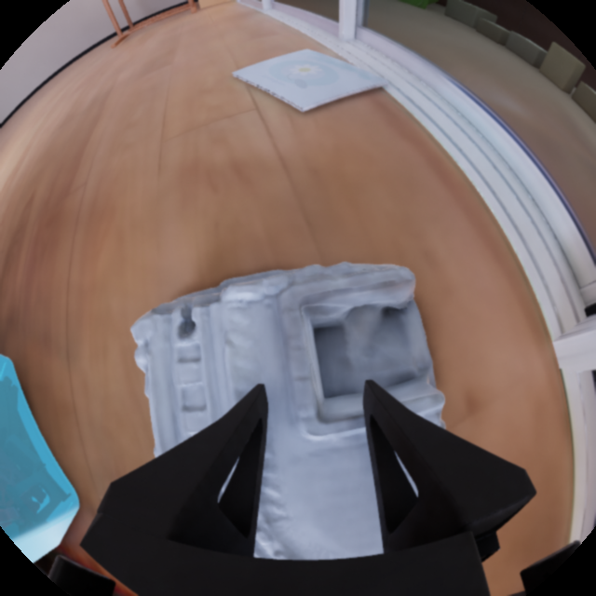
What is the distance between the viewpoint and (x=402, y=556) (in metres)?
0.022

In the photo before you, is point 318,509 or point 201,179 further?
point 201,179

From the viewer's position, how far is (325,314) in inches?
6.21

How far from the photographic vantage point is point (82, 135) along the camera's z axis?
368 mm

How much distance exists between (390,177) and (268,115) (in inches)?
7.74

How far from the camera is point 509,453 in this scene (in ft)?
0.513

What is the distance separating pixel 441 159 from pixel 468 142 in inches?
3.17

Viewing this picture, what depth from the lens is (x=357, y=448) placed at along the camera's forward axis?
0.110 meters

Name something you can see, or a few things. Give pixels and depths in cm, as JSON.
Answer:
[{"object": "white door track", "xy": [528, 223], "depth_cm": 22.4}, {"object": "pale blue picture book", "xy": [295, 82], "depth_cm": 31.6}]

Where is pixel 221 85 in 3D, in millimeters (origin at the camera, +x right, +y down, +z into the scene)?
(-142, -393, 349)

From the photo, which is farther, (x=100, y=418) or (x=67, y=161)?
(x=67, y=161)

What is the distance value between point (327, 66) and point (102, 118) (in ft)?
1.678

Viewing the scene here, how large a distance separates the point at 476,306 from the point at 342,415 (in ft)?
0.583

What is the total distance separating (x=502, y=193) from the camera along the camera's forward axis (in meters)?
0.239

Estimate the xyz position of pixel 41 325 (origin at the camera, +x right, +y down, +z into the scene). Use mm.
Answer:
(-347, 37, 225)

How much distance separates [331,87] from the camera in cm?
30.5

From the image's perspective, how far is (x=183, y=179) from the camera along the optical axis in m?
0.270

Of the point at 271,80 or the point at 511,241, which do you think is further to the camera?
the point at 271,80
